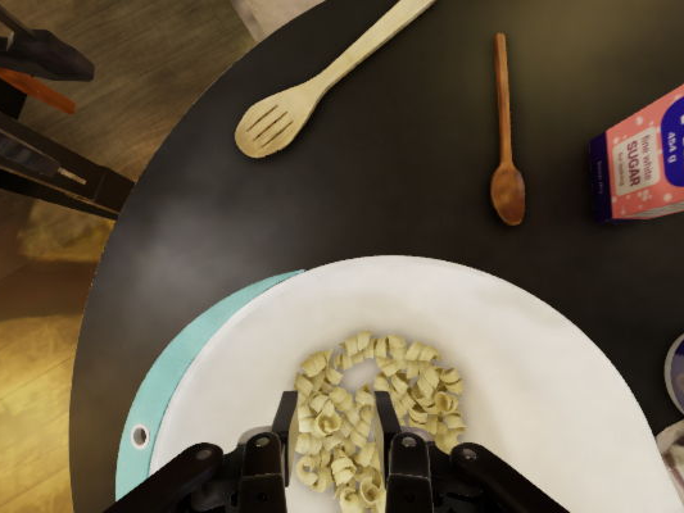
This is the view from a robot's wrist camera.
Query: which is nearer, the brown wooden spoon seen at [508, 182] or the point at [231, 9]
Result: the brown wooden spoon seen at [508, 182]
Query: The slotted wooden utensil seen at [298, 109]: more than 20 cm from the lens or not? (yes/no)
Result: yes
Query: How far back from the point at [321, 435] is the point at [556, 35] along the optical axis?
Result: 8.7 cm
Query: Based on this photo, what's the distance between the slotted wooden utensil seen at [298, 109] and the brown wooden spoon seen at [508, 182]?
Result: 24.8 cm
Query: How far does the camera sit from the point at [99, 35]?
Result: 120.1 cm
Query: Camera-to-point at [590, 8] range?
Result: 39.5 cm
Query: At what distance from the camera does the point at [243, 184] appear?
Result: 36.7 cm
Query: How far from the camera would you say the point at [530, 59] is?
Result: 38.7 cm
